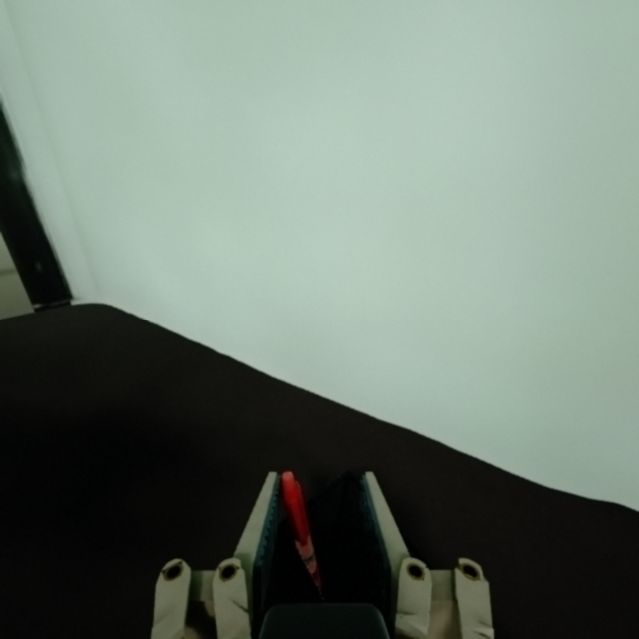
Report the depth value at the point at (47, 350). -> Approx. 17.7in.
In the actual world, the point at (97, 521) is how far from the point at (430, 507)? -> Approx. 12.6in.
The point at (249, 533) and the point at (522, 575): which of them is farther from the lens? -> The point at (522, 575).
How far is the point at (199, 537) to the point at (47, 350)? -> Approx. 17.1in.
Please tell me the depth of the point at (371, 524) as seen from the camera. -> Approx. 4.7in.
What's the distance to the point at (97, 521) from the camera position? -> Approx. 9.5in.
